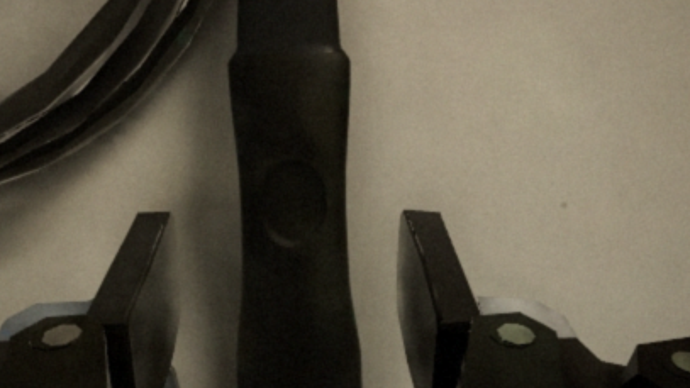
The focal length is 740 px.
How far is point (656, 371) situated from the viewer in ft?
0.28

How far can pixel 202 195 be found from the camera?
0.18m

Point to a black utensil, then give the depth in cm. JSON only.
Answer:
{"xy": [270, 99], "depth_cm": 14.1}

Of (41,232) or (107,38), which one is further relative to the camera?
(41,232)

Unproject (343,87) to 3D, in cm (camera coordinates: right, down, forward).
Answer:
(0.0, -2.1, 14.4)

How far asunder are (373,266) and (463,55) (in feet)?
0.18

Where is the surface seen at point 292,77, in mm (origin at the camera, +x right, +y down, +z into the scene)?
(-10, -22, 141)

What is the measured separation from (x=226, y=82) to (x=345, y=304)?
5.9 cm

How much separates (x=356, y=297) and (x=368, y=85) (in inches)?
2.04

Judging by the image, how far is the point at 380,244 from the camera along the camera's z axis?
18.2 cm

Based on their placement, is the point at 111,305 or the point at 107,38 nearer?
the point at 111,305

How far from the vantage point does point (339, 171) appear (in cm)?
14.9

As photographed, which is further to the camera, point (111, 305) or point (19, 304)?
point (19, 304)

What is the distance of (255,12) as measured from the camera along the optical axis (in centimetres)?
14.1

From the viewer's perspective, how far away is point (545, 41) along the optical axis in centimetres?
17.7

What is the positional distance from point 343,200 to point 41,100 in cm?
6.3

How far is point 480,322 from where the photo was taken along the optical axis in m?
0.09

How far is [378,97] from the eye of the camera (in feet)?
0.58
